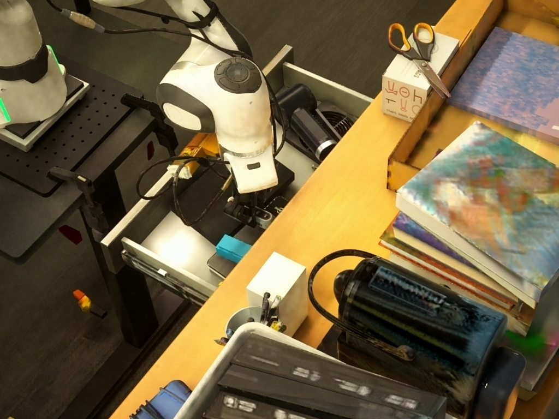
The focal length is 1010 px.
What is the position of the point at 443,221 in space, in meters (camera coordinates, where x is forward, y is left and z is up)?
(1.318, -0.214, -0.015)

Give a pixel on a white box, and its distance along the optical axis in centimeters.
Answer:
(409, 93), 169.8 centimeters

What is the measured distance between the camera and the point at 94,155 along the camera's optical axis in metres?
1.94

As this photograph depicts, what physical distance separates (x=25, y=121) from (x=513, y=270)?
1.05m

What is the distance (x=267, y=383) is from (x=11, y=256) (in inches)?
28.12

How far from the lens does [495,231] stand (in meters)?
1.30

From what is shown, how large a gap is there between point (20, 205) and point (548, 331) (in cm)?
98.8

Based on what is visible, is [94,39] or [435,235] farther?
[94,39]

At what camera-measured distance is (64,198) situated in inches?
74.04

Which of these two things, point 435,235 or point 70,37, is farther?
point 70,37

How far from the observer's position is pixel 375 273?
129.0 centimetres

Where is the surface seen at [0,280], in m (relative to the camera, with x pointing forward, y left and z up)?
(2.772, 0.763, -0.194)

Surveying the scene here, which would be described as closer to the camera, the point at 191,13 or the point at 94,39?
the point at 191,13

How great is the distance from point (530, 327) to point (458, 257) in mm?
164

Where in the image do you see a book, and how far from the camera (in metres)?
(470, 212), 1.326 metres

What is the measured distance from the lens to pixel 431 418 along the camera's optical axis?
3.922 ft

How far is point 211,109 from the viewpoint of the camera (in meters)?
1.52

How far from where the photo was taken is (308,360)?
1291 millimetres

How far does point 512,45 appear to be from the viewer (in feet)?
6.01
